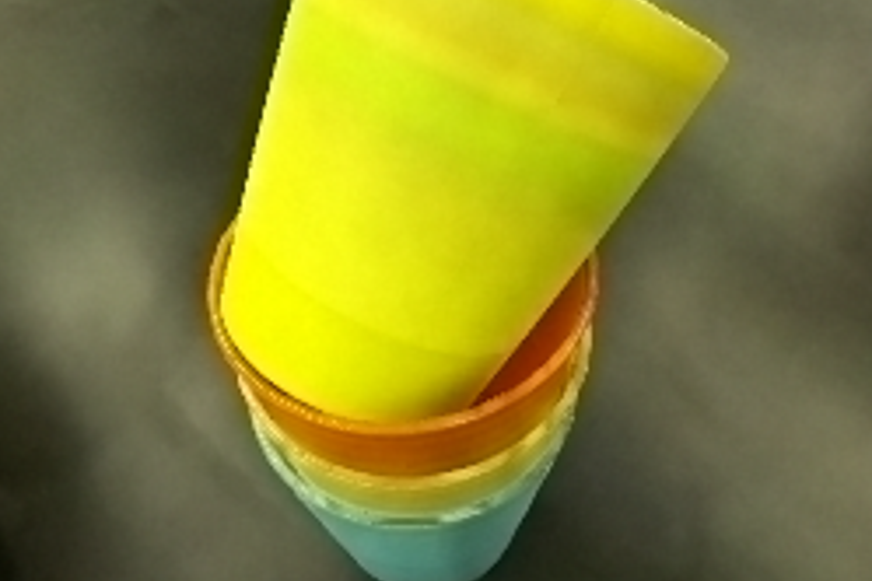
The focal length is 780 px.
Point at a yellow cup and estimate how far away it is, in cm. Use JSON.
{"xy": [443, 180], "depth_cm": 11.0}
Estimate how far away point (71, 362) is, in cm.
28.7
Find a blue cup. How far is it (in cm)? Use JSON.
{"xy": [432, 558], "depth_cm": 17.6}
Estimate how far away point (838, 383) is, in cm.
26.2
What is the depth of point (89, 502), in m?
0.24
